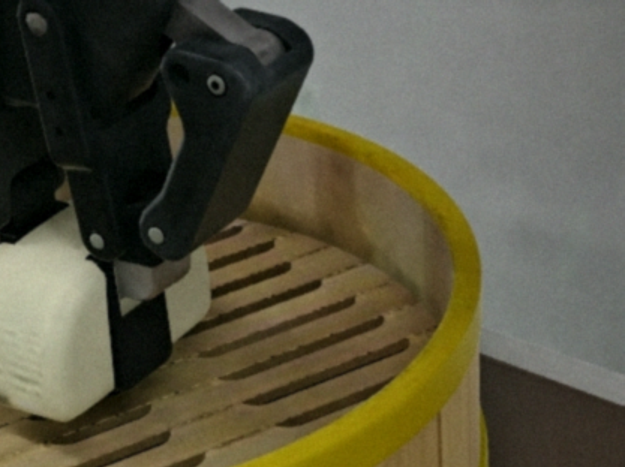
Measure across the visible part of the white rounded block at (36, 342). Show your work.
Physical span ~ 4.6 cm
Edge pixels: (28, 233), (43, 417)
Apparent span = sqrt((43 - 28)**2 + (417 - 233)**2) = 185 px
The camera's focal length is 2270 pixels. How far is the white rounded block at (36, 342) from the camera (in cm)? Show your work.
Depth = focal length * physical span / apparent span = 2270 * 4.6 / 185 = 56.4 cm
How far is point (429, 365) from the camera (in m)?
0.518
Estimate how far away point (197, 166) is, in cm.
50.4
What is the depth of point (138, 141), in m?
0.535
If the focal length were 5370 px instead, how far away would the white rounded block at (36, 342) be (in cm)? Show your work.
Depth = focal length * physical span / apparent span = 5370 * 4.6 / 185 = 133.5 cm
